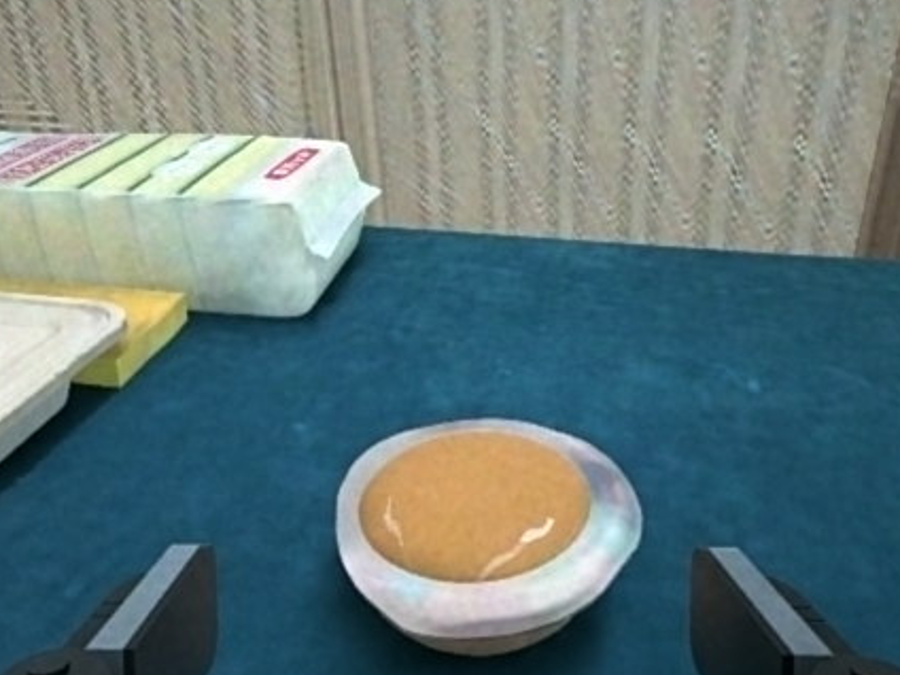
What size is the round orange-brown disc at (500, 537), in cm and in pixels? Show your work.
Actual span ≈ 8.3 cm
Endpoints: (338, 537), (640, 537)
Span in pixels = 640 - 338 = 302 px
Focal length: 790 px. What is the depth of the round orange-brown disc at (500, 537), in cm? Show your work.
Depth = focal length * actual span / span in pixels = 790 * 8.3 / 302 = 21.7 cm
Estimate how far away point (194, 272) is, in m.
0.416
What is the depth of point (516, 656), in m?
0.224
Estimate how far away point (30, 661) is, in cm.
9.8
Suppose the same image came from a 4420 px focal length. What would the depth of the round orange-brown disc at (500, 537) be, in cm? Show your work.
Depth = focal length * actual span / span in pixels = 4420 * 8.3 / 302 = 121.5 cm
